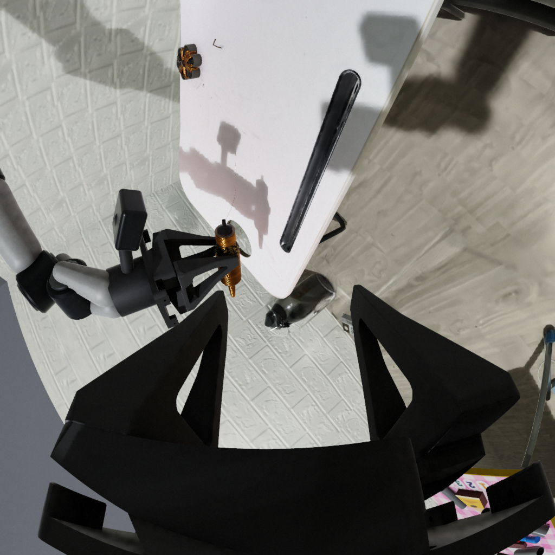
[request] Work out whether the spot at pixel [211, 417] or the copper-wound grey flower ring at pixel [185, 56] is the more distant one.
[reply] copper-wound grey flower ring at pixel [185, 56]
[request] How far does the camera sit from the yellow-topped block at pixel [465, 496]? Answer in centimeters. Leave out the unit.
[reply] 36.3
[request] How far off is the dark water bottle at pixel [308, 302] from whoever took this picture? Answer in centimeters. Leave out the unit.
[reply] 79.0
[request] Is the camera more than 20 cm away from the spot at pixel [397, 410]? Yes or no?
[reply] No.
